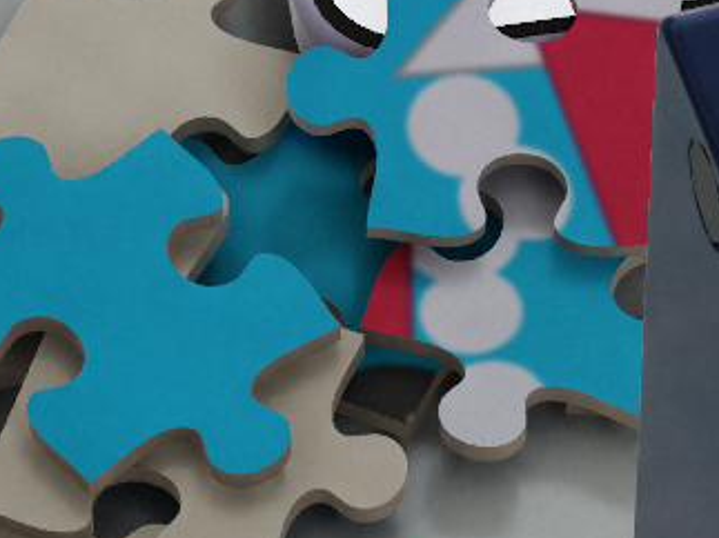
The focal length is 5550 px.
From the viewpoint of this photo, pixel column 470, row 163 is 496 mm away.
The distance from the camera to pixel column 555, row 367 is 488 mm.
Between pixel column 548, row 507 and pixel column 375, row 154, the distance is 40 mm.
